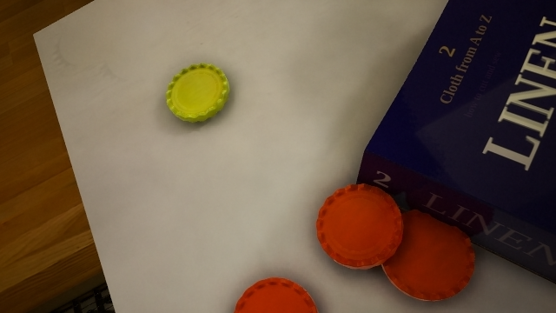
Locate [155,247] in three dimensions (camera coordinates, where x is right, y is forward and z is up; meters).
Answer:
(-0.053, 0.159, -0.039)

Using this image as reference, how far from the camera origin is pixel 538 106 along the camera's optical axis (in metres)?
0.123

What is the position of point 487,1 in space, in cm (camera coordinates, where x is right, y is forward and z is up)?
(8.1, 14.3, 6.0)

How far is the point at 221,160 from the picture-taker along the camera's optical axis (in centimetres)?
17.0

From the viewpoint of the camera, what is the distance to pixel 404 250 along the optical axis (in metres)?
0.135

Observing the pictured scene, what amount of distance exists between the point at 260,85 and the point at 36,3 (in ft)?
4.716

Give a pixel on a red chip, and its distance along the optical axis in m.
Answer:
(446,259), 0.131 m

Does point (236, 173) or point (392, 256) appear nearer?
point (392, 256)

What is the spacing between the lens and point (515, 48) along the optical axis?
133 mm

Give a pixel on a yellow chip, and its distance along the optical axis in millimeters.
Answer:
(203, 91), 182 millimeters

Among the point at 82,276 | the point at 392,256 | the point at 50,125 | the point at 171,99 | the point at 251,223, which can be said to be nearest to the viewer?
the point at 392,256

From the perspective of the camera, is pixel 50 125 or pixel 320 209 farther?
pixel 50 125

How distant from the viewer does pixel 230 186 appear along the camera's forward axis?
0.164 m

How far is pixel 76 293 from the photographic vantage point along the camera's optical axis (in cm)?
81.2

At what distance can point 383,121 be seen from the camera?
0.131 metres

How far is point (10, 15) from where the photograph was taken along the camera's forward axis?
126.0cm

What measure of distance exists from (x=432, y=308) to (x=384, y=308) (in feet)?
0.054

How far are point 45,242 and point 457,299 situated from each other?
986 mm

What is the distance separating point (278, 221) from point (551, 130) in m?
0.101
